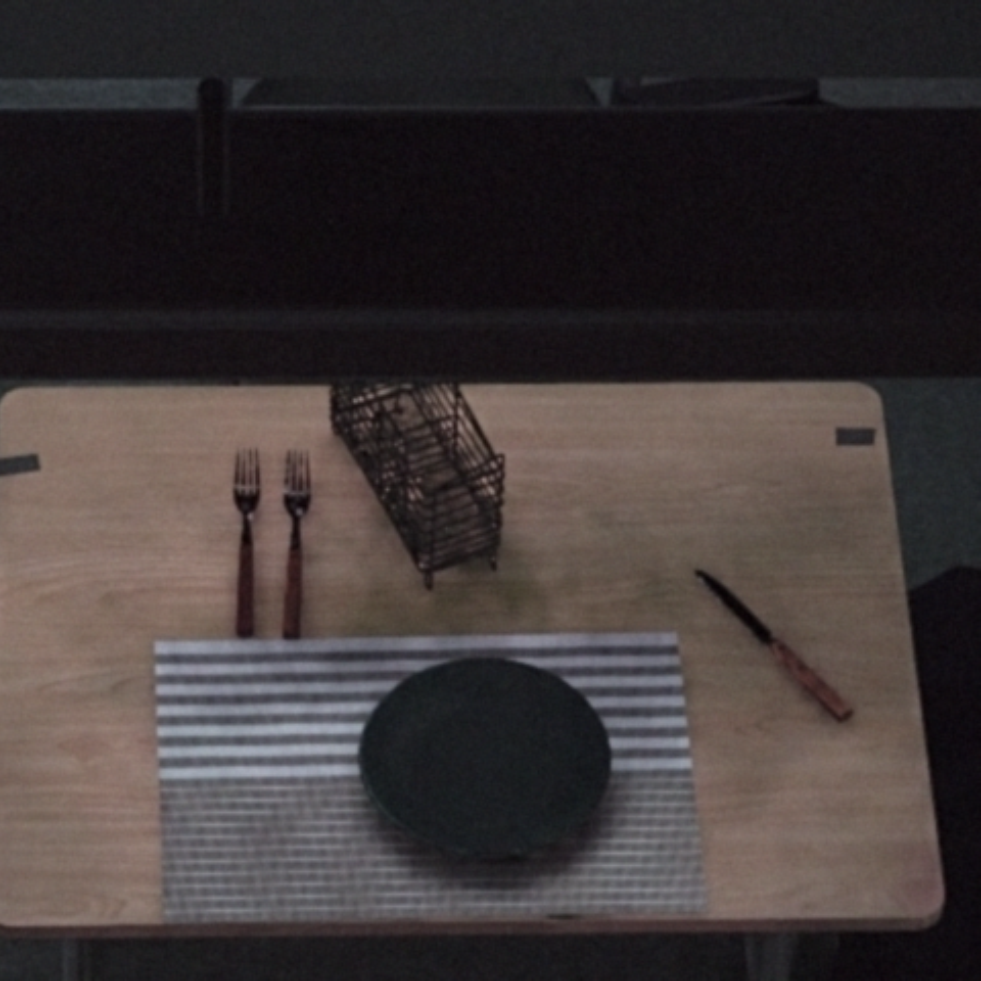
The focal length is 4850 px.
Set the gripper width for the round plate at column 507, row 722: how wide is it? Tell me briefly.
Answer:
Maybe 0.21 metres.
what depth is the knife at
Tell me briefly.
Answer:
4.13 metres from the camera.
